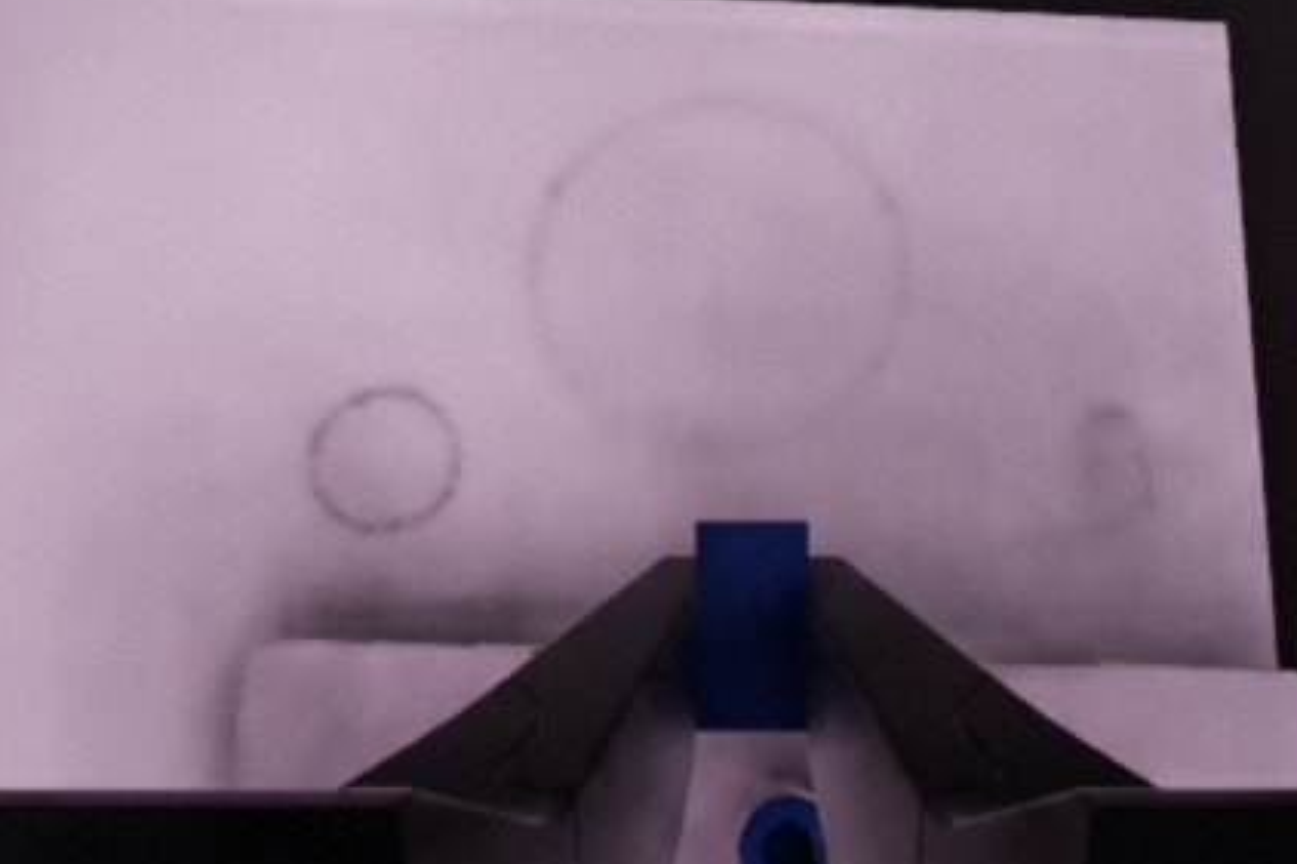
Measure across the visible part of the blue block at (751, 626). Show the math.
Actual size ~ 2.1 cm
Edges: (751, 520), (751, 731)
Apparent size = 731 - 520 = 211 px
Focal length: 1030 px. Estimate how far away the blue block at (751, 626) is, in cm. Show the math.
Distance = focal length * actual size / apparent size = 1030 * 2.1 / 211 = 10.3 cm
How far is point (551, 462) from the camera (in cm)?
16.4
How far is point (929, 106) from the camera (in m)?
0.18
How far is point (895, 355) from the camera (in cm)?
17.0
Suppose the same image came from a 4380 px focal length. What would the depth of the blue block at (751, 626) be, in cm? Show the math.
Distance = focal length * actual size / apparent size = 4380 * 2.1 / 211 = 43.6 cm
